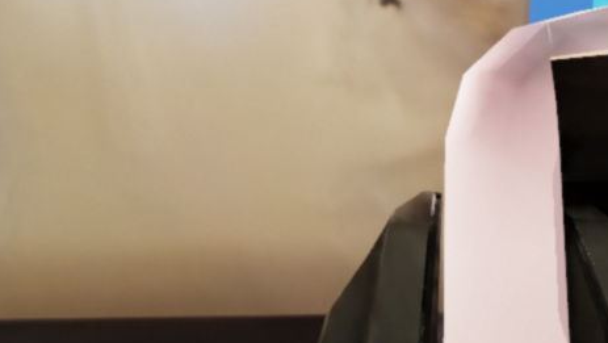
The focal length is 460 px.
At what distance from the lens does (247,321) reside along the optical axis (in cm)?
39.5

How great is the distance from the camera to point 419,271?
0.066 m

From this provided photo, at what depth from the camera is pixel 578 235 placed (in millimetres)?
63

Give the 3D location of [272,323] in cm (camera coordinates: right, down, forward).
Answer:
(-1.4, 11.8, 38.8)

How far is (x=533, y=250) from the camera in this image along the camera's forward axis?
0.223 ft

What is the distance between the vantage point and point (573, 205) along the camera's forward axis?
0.076m

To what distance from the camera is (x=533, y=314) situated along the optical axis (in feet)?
0.218

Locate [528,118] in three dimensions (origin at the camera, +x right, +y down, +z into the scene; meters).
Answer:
(0.040, -0.009, 0.073)

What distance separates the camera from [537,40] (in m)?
0.078

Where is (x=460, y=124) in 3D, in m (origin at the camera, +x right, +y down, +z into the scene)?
(0.033, -0.010, 0.088)

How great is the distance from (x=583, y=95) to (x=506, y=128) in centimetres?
3.0

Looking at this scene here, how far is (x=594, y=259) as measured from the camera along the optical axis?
0.191 ft

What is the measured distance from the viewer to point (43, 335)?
41.2cm
